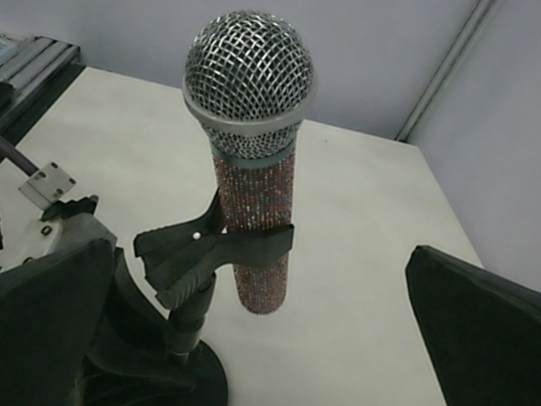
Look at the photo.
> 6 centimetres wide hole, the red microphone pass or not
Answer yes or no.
Yes
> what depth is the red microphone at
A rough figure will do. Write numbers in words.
Twelve centimetres
